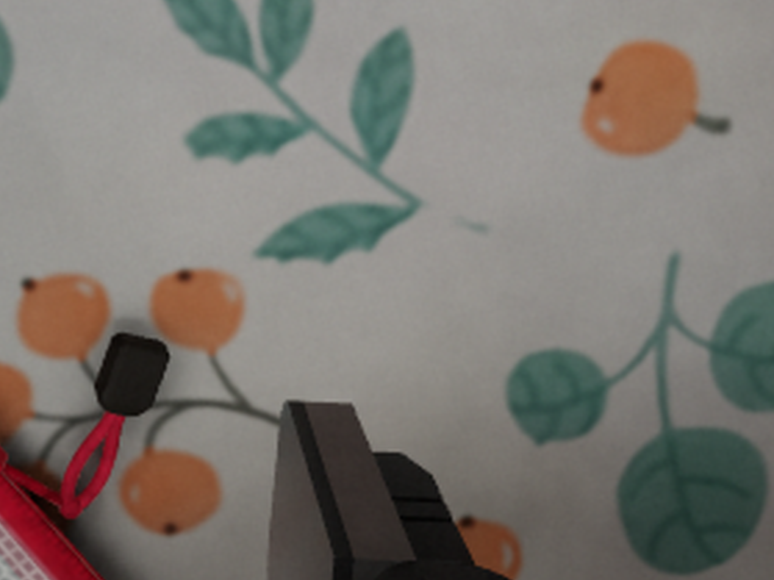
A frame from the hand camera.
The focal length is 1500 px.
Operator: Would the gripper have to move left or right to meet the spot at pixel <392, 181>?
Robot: right
